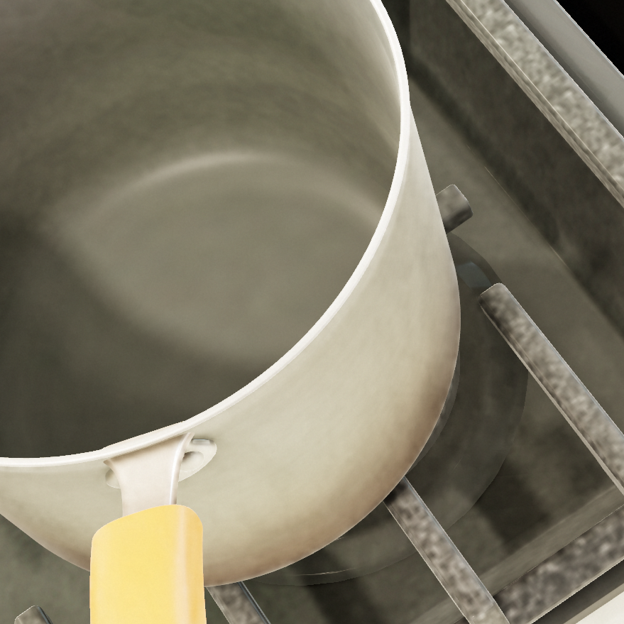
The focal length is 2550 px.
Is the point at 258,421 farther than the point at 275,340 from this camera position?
No

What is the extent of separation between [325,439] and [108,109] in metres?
0.173

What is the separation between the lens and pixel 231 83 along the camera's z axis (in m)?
0.833

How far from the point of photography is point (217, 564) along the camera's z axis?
76.3 centimetres

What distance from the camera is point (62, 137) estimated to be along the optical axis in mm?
842

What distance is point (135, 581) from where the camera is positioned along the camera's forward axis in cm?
61.3

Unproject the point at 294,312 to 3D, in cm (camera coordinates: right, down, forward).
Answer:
(-0.6, 0.0, 82.7)

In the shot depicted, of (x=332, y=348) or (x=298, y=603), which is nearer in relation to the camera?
(x=332, y=348)

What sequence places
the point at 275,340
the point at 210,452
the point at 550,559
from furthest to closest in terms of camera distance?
the point at 275,340 > the point at 550,559 > the point at 210,452

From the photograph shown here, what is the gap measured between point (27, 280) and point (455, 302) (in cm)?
15.8

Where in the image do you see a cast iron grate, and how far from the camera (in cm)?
(622, 530), 77.6 cm

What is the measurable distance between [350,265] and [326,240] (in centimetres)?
1.4

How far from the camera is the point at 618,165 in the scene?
2.699 feet

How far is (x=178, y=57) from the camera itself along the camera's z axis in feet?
2.707

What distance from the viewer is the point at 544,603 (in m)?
0.776

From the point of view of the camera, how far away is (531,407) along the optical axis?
2.796ft

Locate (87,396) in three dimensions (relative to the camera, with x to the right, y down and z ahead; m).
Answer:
(-0.074, 0.028, 0.835)

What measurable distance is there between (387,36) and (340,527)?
0.506ft
